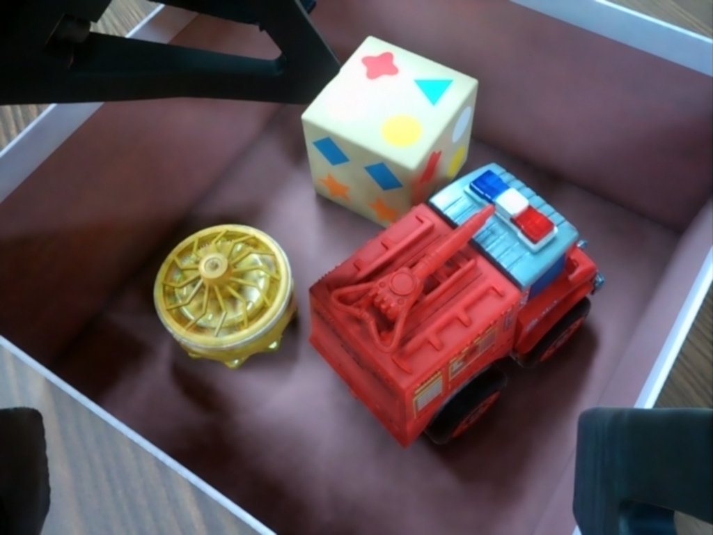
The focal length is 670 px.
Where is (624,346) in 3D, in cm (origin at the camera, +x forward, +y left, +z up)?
(25.4, -10.1, -3.0)

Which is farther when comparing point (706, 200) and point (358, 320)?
point (706, 200)

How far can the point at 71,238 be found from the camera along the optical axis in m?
0.24

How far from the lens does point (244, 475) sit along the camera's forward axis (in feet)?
0.78

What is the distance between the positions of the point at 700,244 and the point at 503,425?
0.09 metres

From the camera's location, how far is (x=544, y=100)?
10.34 inches

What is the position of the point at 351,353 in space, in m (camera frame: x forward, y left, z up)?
(0.199, 0.002, -0.025)

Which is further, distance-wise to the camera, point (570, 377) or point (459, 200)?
point (570, 377)

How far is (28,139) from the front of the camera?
0.20 m

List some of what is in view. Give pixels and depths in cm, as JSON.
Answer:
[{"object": "red toy fire truck", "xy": [420, 324], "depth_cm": 19.0}, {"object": "cream toy cube", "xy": [416, 113], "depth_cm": 25.0}, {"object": "yellow round toy", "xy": [242, 305], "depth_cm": 24.3}]

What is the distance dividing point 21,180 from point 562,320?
17.9 cm

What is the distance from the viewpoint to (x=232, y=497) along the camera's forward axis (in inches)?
9.24

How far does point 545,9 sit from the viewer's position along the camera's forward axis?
230mm

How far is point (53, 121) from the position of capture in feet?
0.68

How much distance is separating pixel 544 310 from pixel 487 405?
41mm

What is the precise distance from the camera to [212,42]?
0.26m

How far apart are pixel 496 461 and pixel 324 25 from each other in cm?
19.9

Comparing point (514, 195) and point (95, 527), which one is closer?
point (514, 195)
